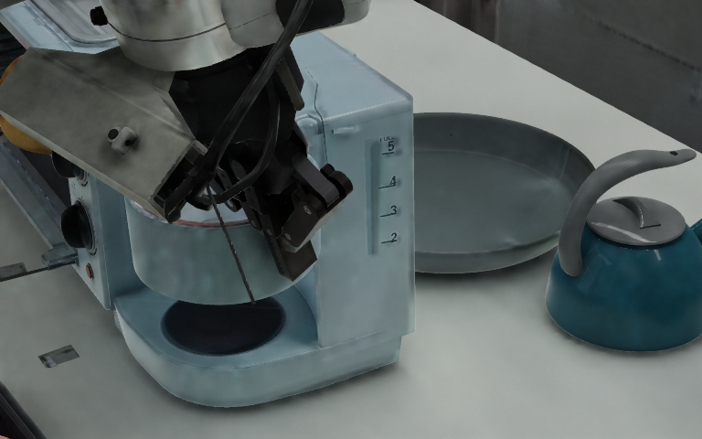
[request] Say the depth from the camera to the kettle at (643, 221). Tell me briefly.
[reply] Approximately 107.2 centimetres.
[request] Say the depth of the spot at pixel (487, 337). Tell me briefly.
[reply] Approximately 109.8 centimetres.
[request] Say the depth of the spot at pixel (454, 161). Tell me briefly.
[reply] Approximately 134.2 centimetres.
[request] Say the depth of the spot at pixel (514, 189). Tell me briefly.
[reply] Approximately 129.3 centimetres.
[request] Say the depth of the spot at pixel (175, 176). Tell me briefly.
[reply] Approximately 67.1 centimetres.
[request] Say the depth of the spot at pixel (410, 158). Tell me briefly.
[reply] Approximately 98.3 centimetres.
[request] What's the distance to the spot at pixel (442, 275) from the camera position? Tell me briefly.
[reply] Its depth is about 117.5 centimetres.
